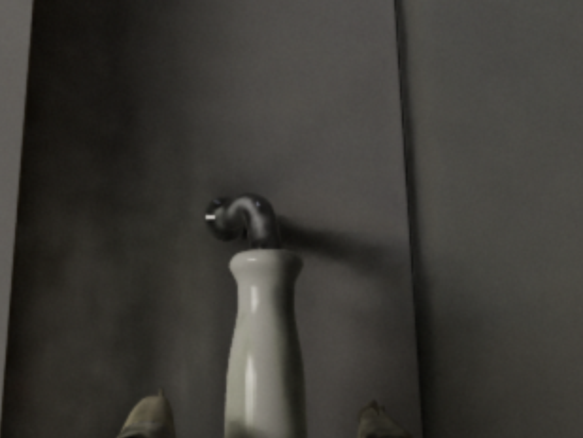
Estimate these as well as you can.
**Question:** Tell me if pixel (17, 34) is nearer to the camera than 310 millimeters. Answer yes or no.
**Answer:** yes

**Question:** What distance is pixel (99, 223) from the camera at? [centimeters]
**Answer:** 19.4 centimeters

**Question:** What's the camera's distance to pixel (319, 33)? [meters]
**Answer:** 0.244 meters

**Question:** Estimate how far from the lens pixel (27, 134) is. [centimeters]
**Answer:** 19.0 centimeters

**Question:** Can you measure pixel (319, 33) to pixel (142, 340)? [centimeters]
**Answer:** 11.9 centimeters

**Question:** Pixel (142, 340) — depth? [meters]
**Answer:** 0.194 meters

